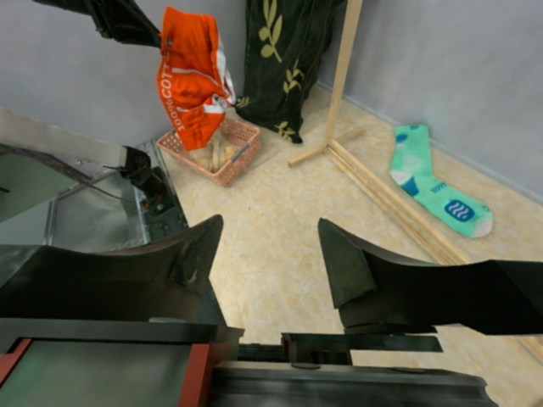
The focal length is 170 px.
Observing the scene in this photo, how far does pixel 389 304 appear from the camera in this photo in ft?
0.219

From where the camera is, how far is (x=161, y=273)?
73mm

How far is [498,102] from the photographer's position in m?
0.369

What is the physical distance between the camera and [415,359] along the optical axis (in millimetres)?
280

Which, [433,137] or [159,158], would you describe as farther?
[159,158]

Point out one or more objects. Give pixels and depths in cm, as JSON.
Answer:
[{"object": "pink basket", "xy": [223, 181], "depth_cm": 48.6}, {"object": "orange underwear", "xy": [188, 42], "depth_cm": 35.3}, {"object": "green sock", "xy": [445, 209], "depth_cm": 38.7}, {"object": "wooden drying rack stand", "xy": [434, 246], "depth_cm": 34.1}]

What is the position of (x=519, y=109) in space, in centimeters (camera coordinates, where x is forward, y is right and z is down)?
(35.2, 52.4, -19.8)

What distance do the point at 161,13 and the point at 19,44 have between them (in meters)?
0.356

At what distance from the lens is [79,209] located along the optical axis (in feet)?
2.016

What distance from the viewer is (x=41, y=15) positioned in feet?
1.331

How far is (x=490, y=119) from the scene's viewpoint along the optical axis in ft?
1.284

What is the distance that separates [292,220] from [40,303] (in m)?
0.411

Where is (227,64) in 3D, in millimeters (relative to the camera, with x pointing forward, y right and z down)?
(676, -177, -563)

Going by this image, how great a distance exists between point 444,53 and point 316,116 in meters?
0.338

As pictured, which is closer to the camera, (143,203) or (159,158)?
(143,203)

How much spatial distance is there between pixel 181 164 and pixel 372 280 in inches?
25.87

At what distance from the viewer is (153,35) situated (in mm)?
338

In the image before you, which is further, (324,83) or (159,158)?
(324,83)
